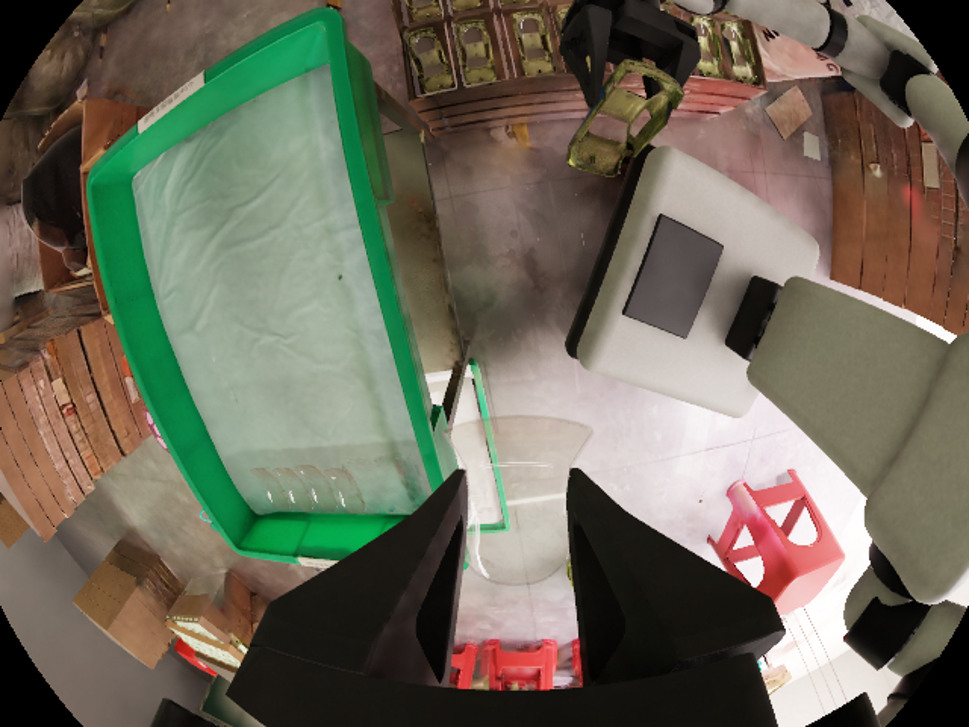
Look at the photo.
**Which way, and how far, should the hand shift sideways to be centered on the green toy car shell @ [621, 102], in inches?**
Right 3.3 inches.

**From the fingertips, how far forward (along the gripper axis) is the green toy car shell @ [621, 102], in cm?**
20.9 centimeters.

